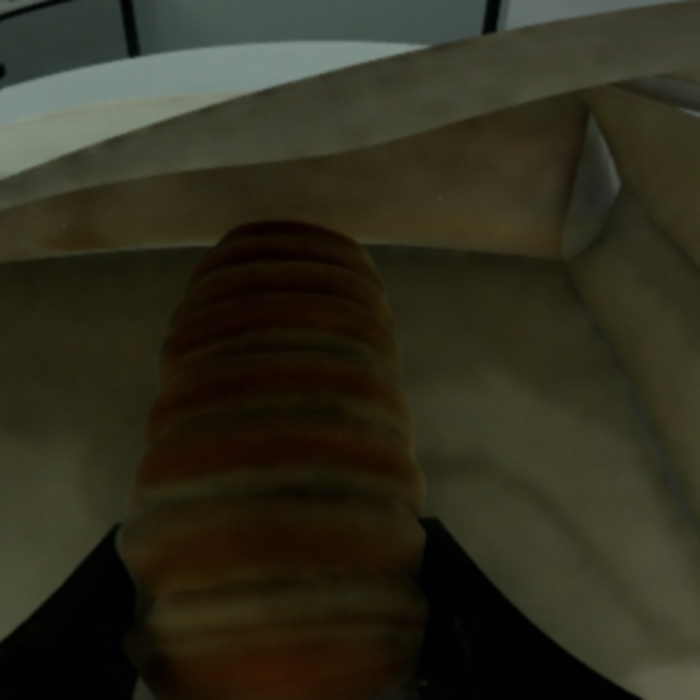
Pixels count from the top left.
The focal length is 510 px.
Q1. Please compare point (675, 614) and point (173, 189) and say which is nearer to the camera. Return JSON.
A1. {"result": "point (675, 614)"}

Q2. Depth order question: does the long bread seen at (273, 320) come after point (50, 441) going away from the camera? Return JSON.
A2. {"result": false}

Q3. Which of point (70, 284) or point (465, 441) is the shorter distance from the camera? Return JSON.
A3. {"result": "point (465, 441)"}

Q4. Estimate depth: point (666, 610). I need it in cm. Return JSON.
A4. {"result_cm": 11}

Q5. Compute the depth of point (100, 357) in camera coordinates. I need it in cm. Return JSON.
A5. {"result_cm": 17}

